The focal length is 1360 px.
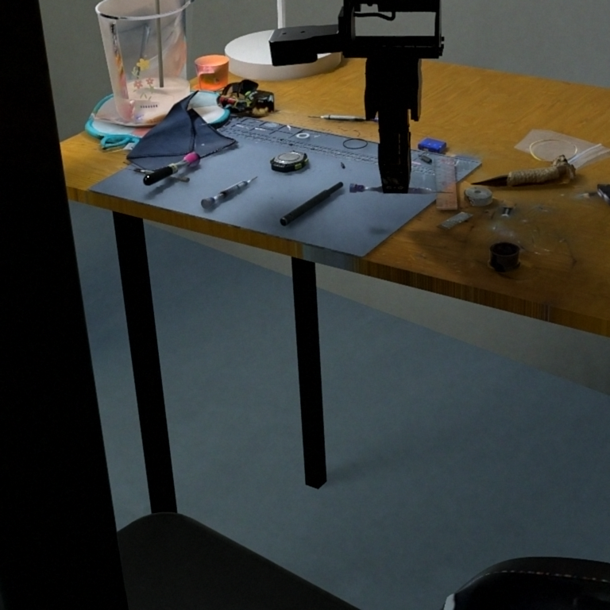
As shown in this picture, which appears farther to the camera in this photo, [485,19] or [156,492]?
[485,19]

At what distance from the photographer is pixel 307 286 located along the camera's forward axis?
225.0 centimetres

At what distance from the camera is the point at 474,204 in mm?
1526

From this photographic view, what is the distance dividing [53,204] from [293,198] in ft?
1.346

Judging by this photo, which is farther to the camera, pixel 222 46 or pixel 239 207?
pixel 222 46

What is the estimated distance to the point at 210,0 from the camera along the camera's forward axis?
3010mm

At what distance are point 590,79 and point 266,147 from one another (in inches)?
36.11

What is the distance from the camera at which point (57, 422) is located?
129.8 centimetres

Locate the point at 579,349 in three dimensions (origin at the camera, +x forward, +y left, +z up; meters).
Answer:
(2.671, -0.538, -0.088)

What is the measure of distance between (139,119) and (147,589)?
0.625 metres

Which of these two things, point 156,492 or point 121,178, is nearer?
point 121,178

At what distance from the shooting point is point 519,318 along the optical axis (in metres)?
2.746

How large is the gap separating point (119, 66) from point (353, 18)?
45.0cm

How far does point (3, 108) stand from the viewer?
1146 mm

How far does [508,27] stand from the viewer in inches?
98.07

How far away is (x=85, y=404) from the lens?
51.91 inches

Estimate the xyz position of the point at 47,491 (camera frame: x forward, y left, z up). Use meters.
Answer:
(1.313, 0.248, -0.179)
